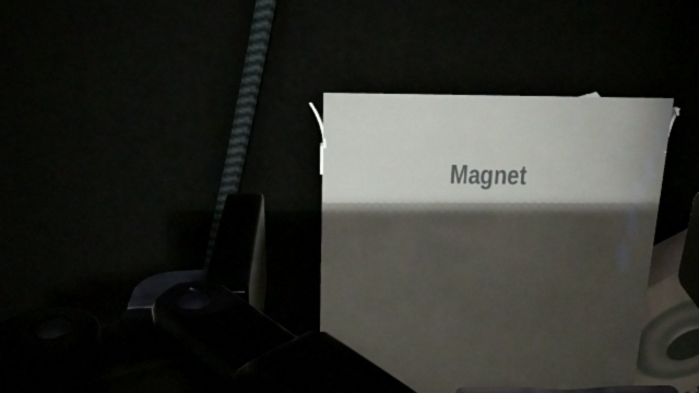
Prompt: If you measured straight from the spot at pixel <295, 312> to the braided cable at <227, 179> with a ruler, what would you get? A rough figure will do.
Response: Looks like 2 in.

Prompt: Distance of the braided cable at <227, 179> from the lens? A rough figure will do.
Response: Maybe 8 in.

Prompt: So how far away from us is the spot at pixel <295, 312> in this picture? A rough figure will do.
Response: 9 in, roughly.

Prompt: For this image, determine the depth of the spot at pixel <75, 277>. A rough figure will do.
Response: About 9 in.

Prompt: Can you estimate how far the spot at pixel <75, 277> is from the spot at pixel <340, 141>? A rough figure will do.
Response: roughly 3 in

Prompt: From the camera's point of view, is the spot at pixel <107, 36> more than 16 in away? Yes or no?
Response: No

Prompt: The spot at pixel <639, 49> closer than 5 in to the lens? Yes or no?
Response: No

